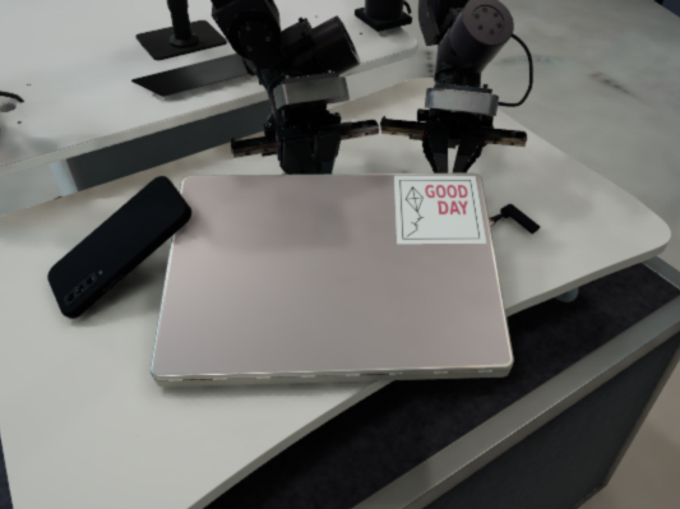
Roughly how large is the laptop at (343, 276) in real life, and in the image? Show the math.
True size ≈ 32.4 cm
Edges: (164, 281), (498, 272)
Apparent size = √((498 − 164)² + (281 − 272)²) = 334 px
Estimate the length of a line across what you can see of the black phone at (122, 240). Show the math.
True size ≈ 16.2 cm
Edges: (56, 299), (179, 192)
Apparent size = √((179 − 56)² + (299 − 192)²) = 163 px
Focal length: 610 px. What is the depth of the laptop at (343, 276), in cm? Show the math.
Distance = focal length × true size / apparent size = 610 × 32.4 / 334 = 59.2 cm
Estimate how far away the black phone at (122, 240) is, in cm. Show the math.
Distance = focal length × true size / apparent size = 610 × 16.2 / 163 = 60.6 cm
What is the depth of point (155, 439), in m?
0.512
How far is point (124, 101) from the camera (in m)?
0.784
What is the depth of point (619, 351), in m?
0.770
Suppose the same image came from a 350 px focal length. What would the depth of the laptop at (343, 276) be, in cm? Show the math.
Distance = focal length × true size / apparent size = 350 × 32.4 / 334 = 34.0 cm
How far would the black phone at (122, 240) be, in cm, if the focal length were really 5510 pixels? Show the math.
Distance = focal length × true size / apparent size = 5510 × 16.2 / 163 = 547.6 cm
